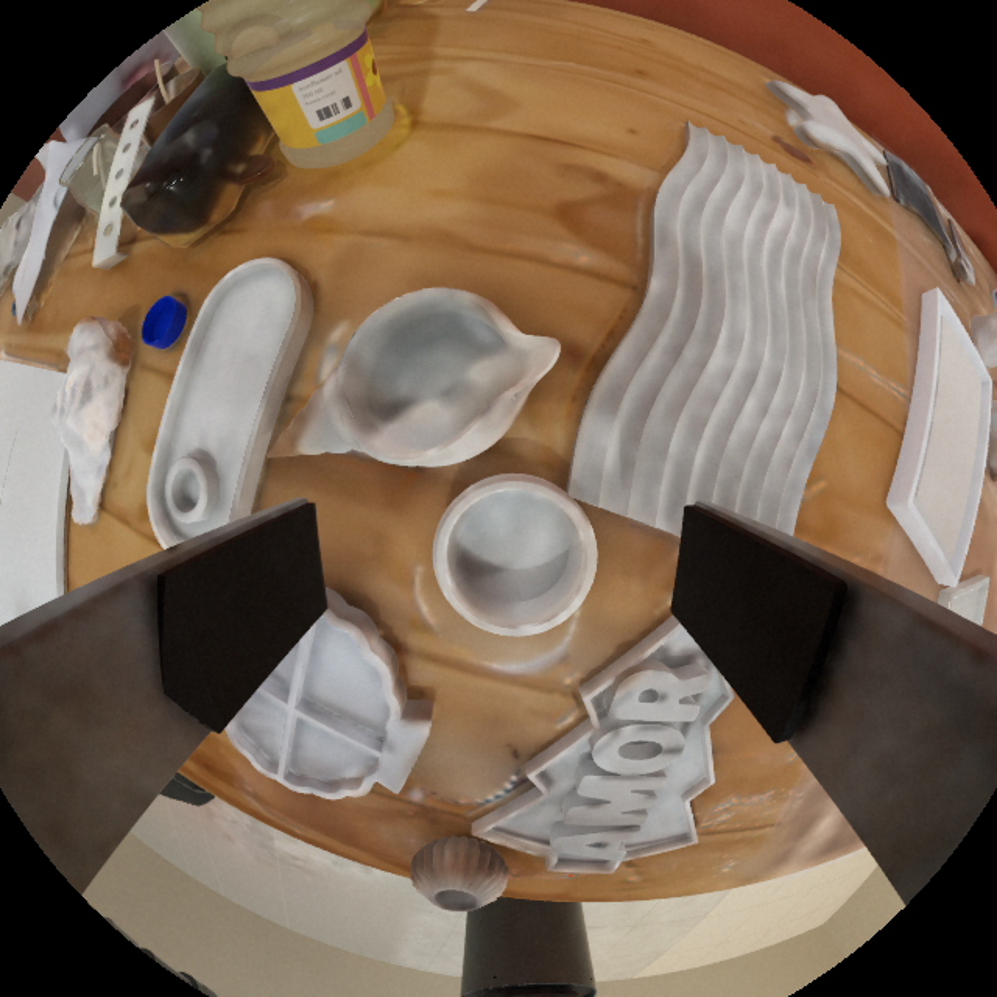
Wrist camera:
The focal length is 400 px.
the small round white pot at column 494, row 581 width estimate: 0.05 metres.
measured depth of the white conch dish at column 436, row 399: 0.15 metres.
